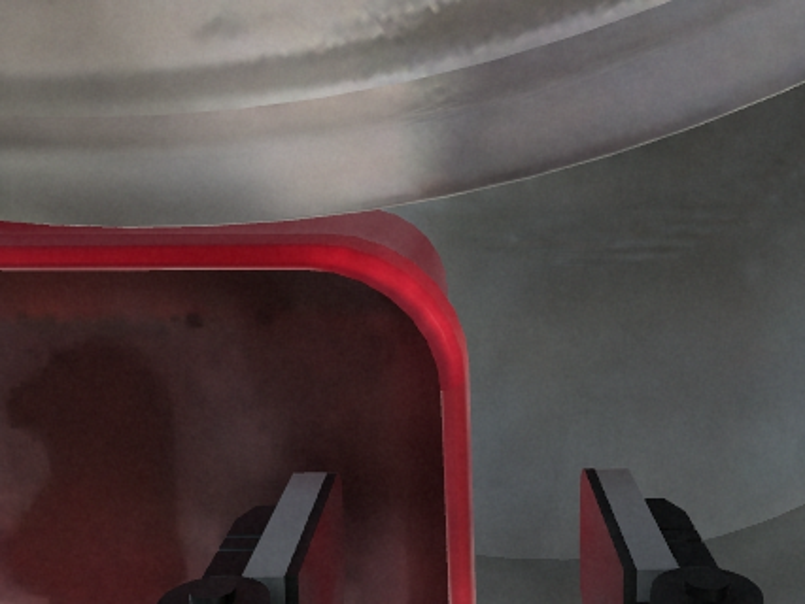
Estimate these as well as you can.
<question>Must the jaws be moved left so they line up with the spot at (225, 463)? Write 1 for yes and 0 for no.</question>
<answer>1</answer>
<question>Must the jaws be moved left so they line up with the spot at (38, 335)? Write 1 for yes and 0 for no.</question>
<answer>1</answer>
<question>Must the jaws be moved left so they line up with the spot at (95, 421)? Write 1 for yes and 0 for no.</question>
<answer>1</answer>
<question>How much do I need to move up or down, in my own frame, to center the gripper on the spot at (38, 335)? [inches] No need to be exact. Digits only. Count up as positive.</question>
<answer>+1</answer>
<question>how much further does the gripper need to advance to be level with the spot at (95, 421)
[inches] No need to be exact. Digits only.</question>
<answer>1</answer>
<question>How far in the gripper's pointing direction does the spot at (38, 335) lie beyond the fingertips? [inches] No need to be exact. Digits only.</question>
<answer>1</answer>
